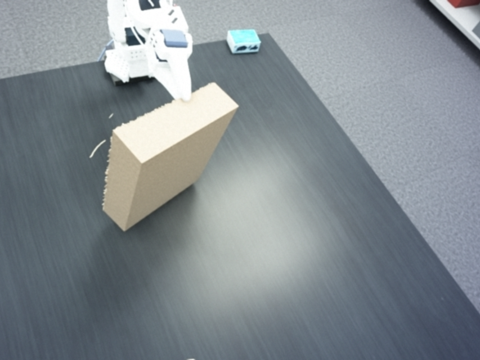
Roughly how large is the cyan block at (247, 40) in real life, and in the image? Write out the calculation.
True size ≈ 8.1 cm
Endpoints: (228, 42), (259, 40)
Size in pixels = sqrt((259 - 228)^2 + (42 - 40)^2) = 31 px
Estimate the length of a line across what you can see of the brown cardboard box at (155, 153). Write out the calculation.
True size ≈ 22.5 cm
Endpoints: (104, 190), (233, 100)
Size in pixels = sqrt((233 - 104)^2 + (190 - 100)^2) = 157 px
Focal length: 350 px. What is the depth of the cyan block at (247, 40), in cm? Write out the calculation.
Depth = focal length * true size / size in pixels = 350 * 8.1 / 31 = 91.5 cm
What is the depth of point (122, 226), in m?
0.558
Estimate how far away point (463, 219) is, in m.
1.388
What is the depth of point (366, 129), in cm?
151.4
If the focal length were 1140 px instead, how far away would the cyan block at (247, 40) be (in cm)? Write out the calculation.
Depth = focal length * true size / size in pixels = 1140 * 8.1 / 31 = 297.9 cm
